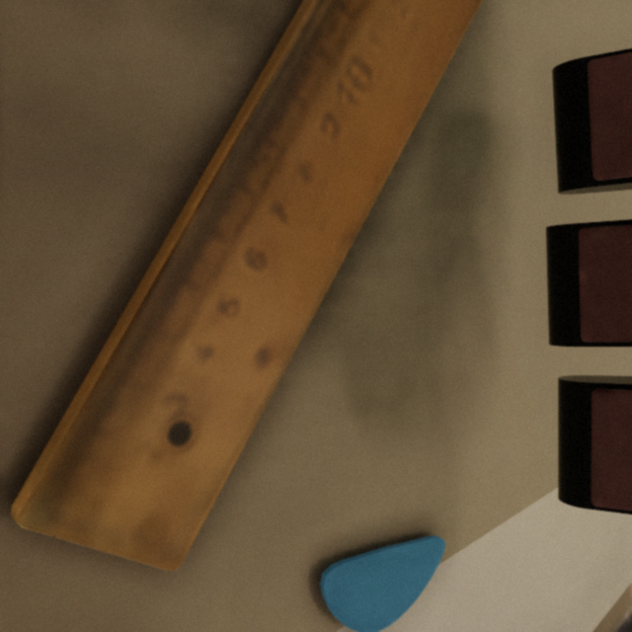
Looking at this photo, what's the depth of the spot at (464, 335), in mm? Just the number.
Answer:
184
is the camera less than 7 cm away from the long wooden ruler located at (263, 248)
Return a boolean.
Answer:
False
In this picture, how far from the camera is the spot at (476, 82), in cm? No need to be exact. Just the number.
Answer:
17
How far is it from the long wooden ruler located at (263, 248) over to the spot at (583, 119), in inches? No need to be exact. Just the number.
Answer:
3
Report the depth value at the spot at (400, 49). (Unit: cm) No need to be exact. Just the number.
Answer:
14
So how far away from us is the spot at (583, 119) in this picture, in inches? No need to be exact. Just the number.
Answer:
6
